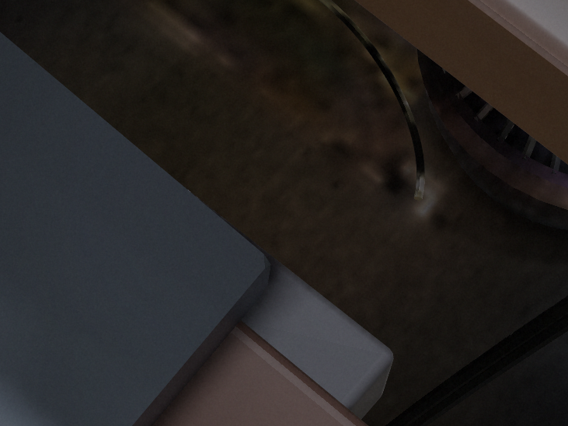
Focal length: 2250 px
Input: The spot at (483, 295) and the spot at (410, 6): which of them is farther from the lens?
Output: the spot at (483, 295)
Input: Tell me the distance from the camera to the spot at (545, 381). (Unit: feet)
Output: approximately 4.2 ft
Input: Estimate the real-world distance between the spot at (182, 141) and the spot at (385, 73). (Unit: feet)
Output: approximately 0.4 ft
Input: Let me know the depth of the spot at (182, 141). (Unit: feet)
Output: approximately 4.3 ft
Input: Estimate depth: the spot at (323, 104). (Unit: feet)
Output: approximately 4.4 ft
Input: What's the depth to the spot at (381, 257), in feet?
Output: approximately 4.2 ft
Input: Depth to the spot at (385, 73), please. (Unit: feet)
Output: approximately 4.4 ft
